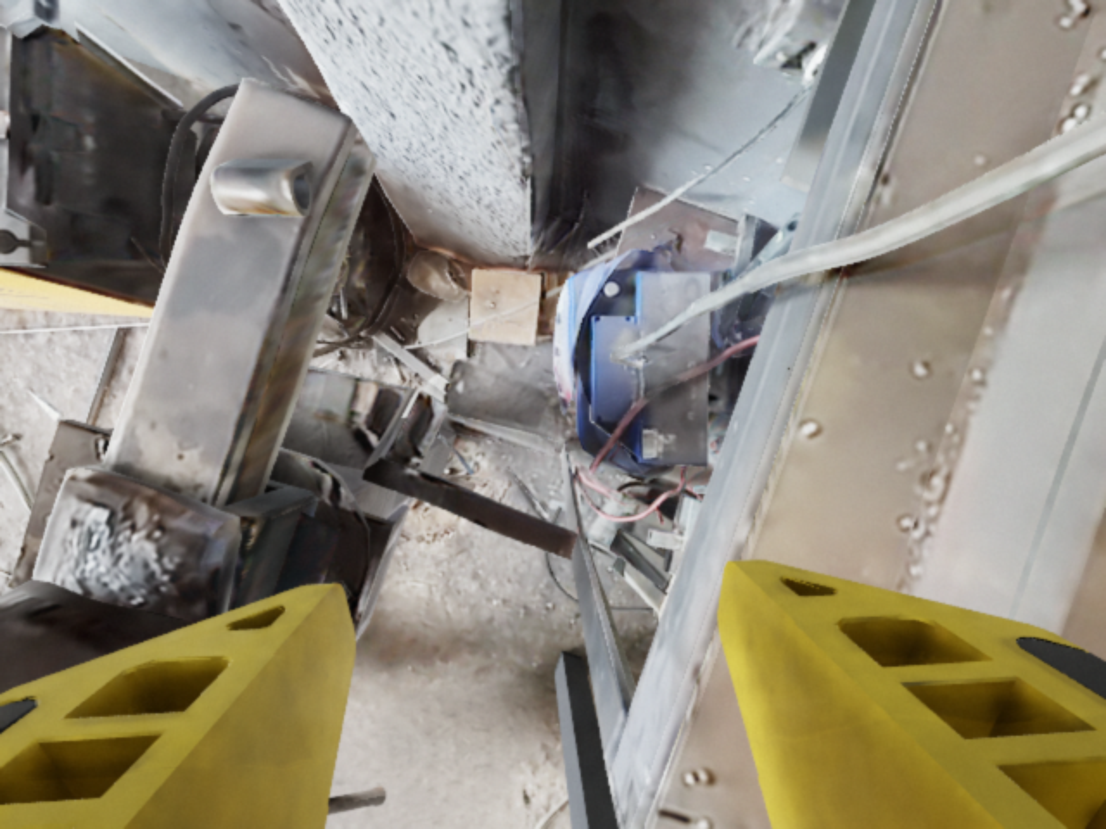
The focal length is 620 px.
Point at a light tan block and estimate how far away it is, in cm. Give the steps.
Position in the image: (496, 313)
Opposite edges: (500, 343), (507, 273)
Size in pixels = sqrt((507 - 500)^2 + (343 - 273)^2) = 70 px
Actual size ≈ 11.8 cm
Depth = focal length * actual size / size in pixels = 620 * 11.8 / 70 = 104.5 cm
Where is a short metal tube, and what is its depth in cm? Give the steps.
Position in the image: (260, 196)
Opposite edges: (261, 158), (261, 215)
Size in pixels = 215 - 158 = 57 px
Actual size ≈ 2.5 cm
Depth = focal length * actual size / size in pixels = 620 * 2.5 / 57 = 27.2 cm
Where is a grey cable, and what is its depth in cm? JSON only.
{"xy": [1020, 175], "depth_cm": 10.9}
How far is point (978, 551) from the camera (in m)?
0.148
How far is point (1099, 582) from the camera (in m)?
0.128
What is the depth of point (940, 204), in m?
0.124
